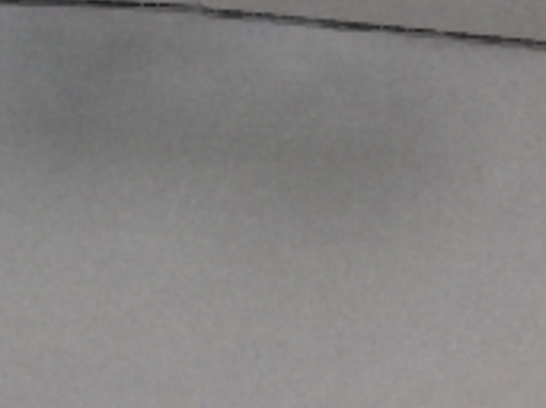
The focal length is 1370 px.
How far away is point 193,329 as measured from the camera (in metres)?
1.267

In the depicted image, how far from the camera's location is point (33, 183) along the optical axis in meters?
1.332

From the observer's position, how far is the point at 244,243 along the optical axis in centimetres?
129.8

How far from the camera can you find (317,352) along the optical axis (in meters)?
1.252

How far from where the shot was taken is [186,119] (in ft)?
4.435

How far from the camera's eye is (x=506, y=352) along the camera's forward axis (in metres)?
1.243

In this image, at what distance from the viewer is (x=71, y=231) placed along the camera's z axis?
1311 millimetres

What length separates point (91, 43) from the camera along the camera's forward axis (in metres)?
1.390

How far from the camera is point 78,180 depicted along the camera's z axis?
4.369ft
